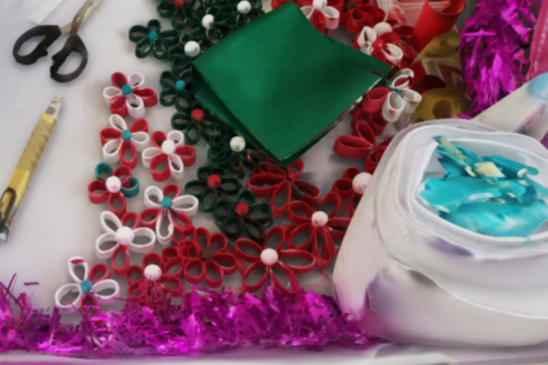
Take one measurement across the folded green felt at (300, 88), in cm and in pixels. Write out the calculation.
Actual size ≈ 12.6 cm
Edge pixels: (241, 26), (335, 126)
Size in the image = √((335 - 241)² + (126 - 26)²) = 137 px
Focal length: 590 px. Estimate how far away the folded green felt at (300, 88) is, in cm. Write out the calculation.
Depth = focal length · actual size / size in the image = 590 · 12.6 / 137 = 54.3 cm
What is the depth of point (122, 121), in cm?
52.6
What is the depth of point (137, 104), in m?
0.55
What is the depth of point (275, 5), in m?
0.59
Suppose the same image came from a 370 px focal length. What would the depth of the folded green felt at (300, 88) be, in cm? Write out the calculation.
Depth = focal length · actual size / size in the image = 370 · 12.6 / 137 = 34.0 cm
